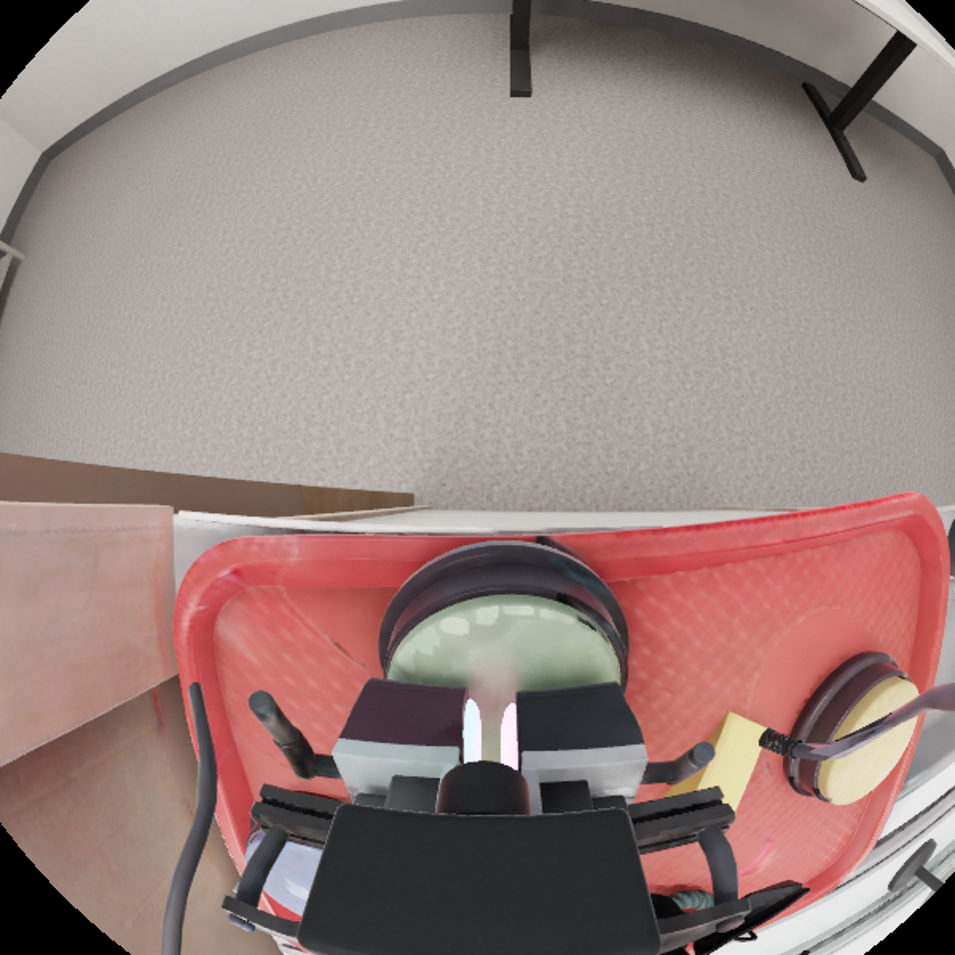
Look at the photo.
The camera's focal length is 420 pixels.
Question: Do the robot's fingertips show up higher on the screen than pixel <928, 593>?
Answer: no

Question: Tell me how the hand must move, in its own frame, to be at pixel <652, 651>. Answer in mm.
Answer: right: 64; down: 19; forward: 42

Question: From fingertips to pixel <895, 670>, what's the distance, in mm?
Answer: 202

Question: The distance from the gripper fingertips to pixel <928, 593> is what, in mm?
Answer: 255

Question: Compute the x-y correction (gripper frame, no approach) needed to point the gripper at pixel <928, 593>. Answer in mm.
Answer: right: 252; down: 18

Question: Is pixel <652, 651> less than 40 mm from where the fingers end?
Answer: no

